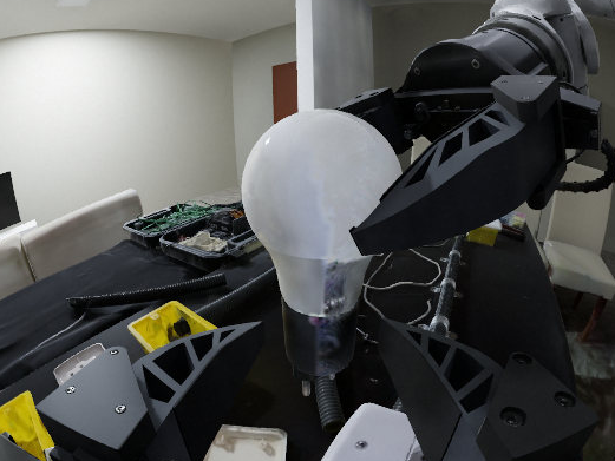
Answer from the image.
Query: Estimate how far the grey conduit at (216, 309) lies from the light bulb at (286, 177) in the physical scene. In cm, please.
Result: 30.6 cm
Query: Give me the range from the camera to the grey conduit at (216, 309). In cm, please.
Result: 33.9 cm
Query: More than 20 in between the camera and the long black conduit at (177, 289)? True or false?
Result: false
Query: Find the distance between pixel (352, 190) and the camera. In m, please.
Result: 0.076 m
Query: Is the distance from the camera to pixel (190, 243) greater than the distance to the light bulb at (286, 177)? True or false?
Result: true
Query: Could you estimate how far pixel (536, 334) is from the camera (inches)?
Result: 10.8 in
